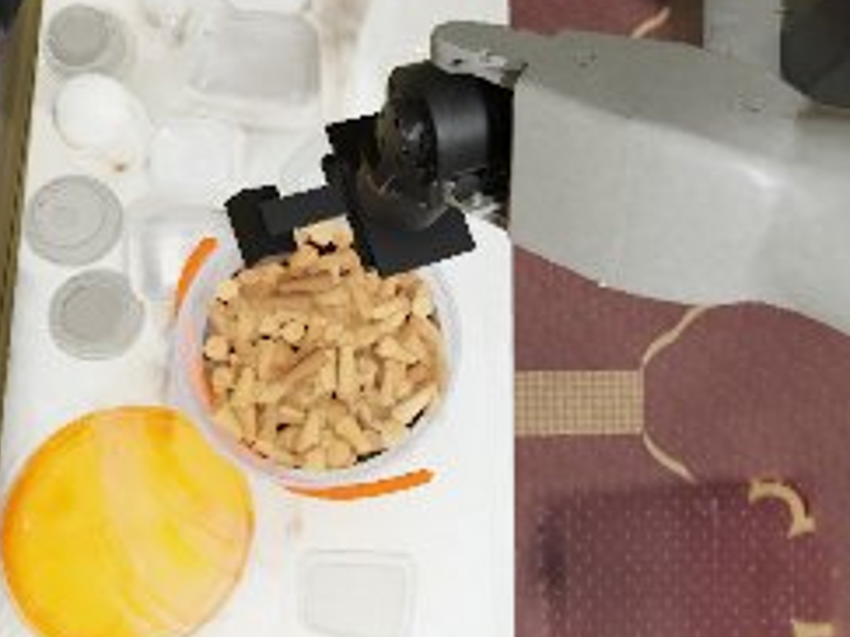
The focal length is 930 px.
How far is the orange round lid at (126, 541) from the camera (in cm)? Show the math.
True size ≈ 21.1 cm
Opposite edges: (33, 448), (209, 624)
Apparent size = sqrt((209 - 33)^2 + (624 - 448)^2) = 249 px
Distance = focal length * true size / apparent size = 930 * 21.1 / 249 = 78.8 cm
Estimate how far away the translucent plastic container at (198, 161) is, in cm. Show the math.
True size ≈ 7.3 cm
Opposite edges: (150, 161), (237, 161)
Apparent size = 237 - 150 = 87 px
Distance = focal length * true size / apparent size = 930 * 7.3 / 87 = 78.0 cm
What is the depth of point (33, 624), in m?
0.762
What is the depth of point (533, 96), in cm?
40.3
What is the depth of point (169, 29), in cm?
82.6
